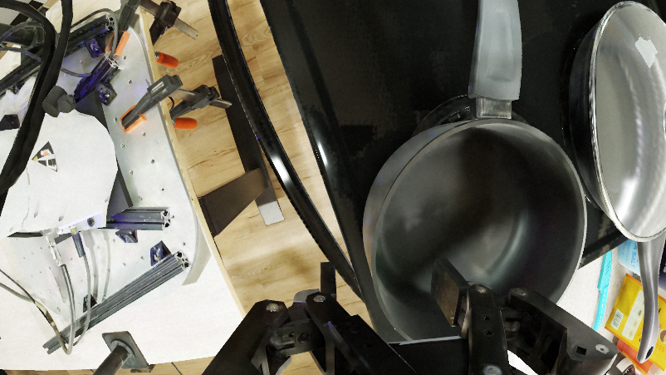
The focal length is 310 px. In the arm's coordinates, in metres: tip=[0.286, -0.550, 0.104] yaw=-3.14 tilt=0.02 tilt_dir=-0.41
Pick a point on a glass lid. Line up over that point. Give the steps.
Glass lid: at (638, 95)
Spot straight below the gripper: (375, 255)
Error right in the picture ≈ 0.251 m
Error up in the picture ≈ 0.136 m
Picture right, in the arm's axes = (cos(yaw), sin(yaw)) = (cos(-3.14), sin(-3.14)) = (-1.000, -0.002)
Picture up, in the arm's axes = (-sin(yaw), cos(yaw)) = (0.002, -1.000)
Move = error right × picture right + error up × picture up = 0.251 × (-1.000, -0.002) + 0.136 × (0.002, -1.000) = (-0.251, -0.137) m
Goal = tip + move = (0.286, -0.550) + (-0.251, -0.137) = (0.035, -0.687) m
Distance to move = √((-0.251)² + (-0.137)²) = 0.286 m
Lined up before moving (within 0.02 m)? 0.286 ≥ 0.02, so no
